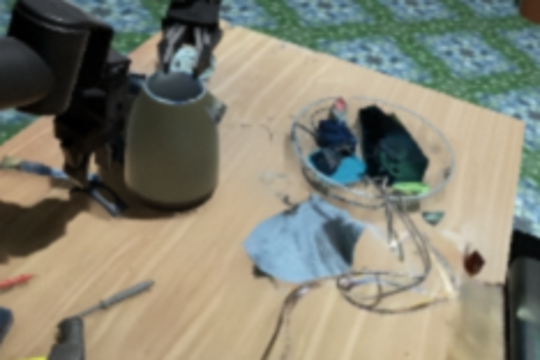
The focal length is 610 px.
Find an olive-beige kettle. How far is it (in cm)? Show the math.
Pixel: (185, 132)
Endpoints: (159, 212), (177, 69)
Apparent size = sqrt((177 - 159)**2 + (212 - 69)**2) = 144 px
True size ~ 22.8 cm
Distance = focal length * true size / apparent size = 610 * 22.8 / 144 = 96.6 cm
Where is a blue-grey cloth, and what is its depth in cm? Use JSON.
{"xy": [275, 245], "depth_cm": 96.9}
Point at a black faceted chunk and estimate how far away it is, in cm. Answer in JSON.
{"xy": [331, 155], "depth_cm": 111.2}
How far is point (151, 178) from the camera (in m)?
0.932
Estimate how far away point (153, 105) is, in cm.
87.7
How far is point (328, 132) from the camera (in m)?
1.174
